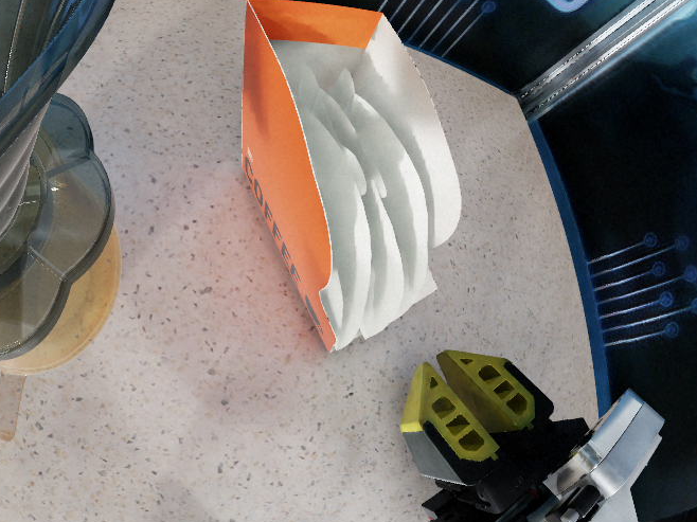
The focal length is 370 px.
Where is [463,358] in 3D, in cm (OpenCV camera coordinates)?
(6.2, 5.3, 19.0)

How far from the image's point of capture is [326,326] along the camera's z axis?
0.17m

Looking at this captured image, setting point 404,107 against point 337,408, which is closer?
point 404,107

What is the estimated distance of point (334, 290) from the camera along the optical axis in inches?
6.18

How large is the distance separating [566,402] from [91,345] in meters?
0.39

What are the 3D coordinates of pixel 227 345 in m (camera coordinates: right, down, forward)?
(-0.065, 0.046, 0.188)

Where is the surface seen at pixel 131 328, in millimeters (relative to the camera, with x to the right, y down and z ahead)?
(-111, 35, 166)

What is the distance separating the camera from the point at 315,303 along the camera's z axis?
17.8 centimetres

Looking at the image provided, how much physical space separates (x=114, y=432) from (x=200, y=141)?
0.18 m

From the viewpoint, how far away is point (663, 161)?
12.59 inches

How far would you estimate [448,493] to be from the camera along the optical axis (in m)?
0.18

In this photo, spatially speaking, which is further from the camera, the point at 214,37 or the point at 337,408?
the point at 214,37

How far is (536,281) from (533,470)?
22.8 centimetres

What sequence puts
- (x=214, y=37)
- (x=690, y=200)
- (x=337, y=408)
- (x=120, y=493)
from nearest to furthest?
1. (x=120, y=493)
2. (x=337, y=408)
3. (x=214, y=37)
4. (x=690, y=200)

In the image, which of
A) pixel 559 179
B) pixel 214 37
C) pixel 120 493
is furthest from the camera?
pixel 559 179

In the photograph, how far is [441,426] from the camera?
0.537 ft

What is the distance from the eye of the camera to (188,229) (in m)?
0.20

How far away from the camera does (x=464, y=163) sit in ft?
1.10

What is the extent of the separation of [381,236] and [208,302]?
10.1cm

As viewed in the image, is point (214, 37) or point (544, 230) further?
point (544, 230)

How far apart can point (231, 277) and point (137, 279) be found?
0.175ft

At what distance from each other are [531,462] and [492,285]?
0.17 meters

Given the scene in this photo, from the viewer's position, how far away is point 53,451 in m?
0.12
